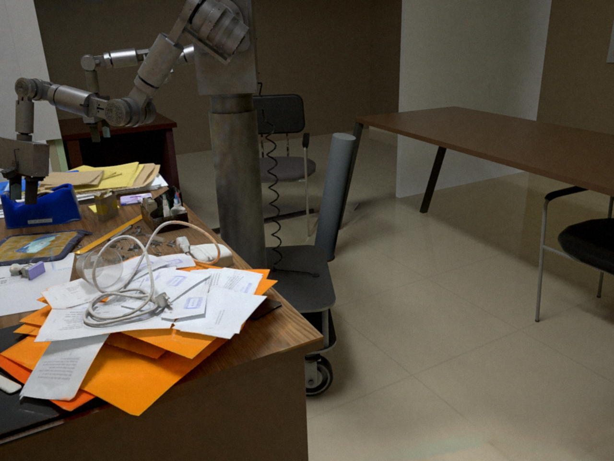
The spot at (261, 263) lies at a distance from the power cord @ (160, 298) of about 0.97 metres.
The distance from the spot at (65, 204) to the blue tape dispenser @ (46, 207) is 0.05 metres.
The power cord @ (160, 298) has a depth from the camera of 0.90 metres.
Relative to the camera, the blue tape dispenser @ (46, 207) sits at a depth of 1.51 metres.
